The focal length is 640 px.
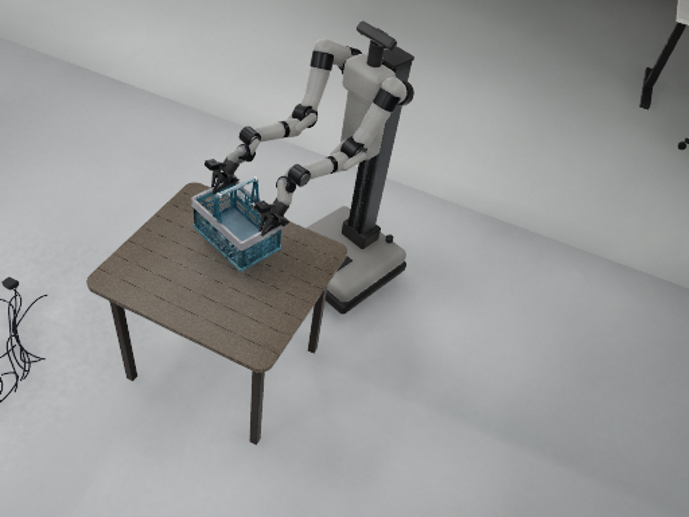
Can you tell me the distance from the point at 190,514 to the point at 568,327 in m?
2.056

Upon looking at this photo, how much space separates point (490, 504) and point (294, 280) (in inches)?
48.28

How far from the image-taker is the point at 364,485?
8.483ft

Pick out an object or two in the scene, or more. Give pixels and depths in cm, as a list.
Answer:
- blue crate [245, 236]: 244.0 cm

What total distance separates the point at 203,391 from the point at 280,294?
2.402 ft

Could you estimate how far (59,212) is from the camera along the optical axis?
3.411 m

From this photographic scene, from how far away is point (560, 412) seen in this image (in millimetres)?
2943

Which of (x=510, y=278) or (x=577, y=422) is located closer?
(x=577, y=422)

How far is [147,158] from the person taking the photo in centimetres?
380.1

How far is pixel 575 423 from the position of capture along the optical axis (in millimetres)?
2913

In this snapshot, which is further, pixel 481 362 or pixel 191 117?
pixel 191 117

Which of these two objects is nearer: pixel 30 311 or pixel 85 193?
pixel 30 311

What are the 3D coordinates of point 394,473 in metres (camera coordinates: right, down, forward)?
(0.209, 0.891, 2.638)

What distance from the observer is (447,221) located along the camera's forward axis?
3.753 metres

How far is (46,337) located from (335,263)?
4.615 feet

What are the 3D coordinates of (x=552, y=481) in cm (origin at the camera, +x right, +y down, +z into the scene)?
(88.4, 94.7, 270.2)

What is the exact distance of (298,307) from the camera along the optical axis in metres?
2.318

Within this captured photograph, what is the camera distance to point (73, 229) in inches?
131.38
